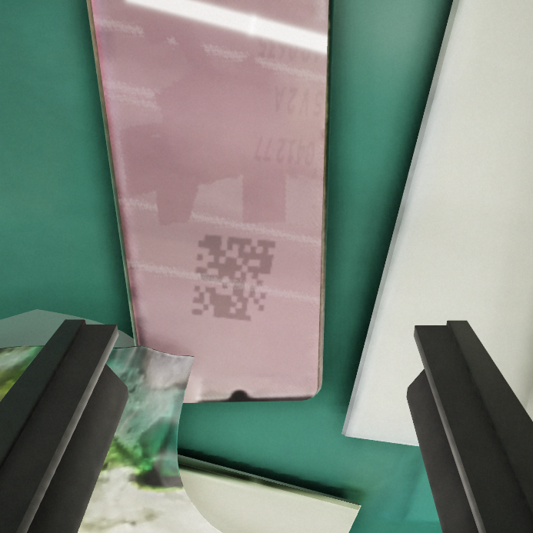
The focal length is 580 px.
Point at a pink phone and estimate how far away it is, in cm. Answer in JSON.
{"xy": [223, 64], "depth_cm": 16.3}
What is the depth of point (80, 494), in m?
0.110
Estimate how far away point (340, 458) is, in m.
0.246
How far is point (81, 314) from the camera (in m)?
0.212
